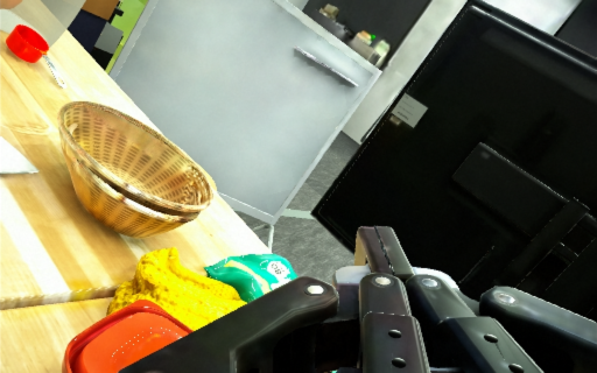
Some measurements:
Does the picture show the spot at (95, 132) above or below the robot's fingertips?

Above.

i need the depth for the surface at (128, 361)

31.7 cm.

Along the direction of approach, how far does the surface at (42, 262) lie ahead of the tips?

26.8 cm.

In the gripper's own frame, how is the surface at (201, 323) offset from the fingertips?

11.7 cm to the left / 18.3 cm down / 23.4 cm forward.

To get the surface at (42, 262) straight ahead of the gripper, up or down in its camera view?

Down.

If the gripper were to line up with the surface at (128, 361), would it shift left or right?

Left.

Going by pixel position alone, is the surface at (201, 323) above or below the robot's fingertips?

Below.

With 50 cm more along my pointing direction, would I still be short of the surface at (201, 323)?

Nope.

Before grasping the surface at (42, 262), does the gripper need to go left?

Yep.

